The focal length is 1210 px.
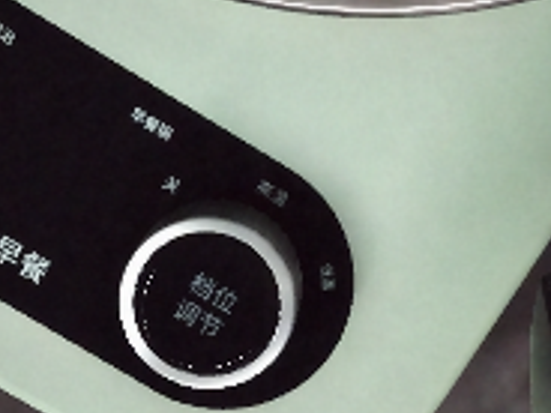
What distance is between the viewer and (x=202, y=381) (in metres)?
0.220

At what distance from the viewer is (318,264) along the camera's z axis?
0.769 ft

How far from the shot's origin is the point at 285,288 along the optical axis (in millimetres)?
217

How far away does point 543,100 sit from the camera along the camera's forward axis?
228 mm

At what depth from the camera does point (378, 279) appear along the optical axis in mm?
235

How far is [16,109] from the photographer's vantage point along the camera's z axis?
0.233 m

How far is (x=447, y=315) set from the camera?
23.5 centimetres

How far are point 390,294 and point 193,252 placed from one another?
4.2 centimetres

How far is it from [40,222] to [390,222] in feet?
0.221

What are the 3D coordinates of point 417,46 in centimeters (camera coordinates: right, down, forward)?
(2.7, -3.0, 22.8)

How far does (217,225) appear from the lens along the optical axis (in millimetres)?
216

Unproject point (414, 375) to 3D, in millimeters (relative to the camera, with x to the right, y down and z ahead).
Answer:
(27, 33, 237)

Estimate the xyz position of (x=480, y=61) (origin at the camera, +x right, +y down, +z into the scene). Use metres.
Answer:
(0.038, -0.027, 0.228)

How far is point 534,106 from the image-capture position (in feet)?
0.749
